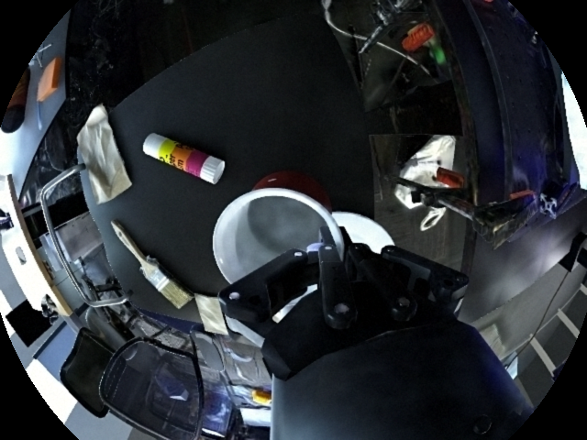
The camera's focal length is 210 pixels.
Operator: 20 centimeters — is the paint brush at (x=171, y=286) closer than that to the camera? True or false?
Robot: False.
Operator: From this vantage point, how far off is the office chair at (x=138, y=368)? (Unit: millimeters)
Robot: 622 millimeters.
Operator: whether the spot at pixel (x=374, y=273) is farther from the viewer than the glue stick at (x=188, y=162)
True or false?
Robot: False.
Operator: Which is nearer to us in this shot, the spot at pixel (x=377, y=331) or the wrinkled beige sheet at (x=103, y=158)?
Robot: The nearer one is the spot at pixel (x=377, y=331).
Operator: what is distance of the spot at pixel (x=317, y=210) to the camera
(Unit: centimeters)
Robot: 13.3 centimeters from the camera.
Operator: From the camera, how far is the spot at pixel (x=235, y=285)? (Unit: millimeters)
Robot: 92 millimeters, roughly.
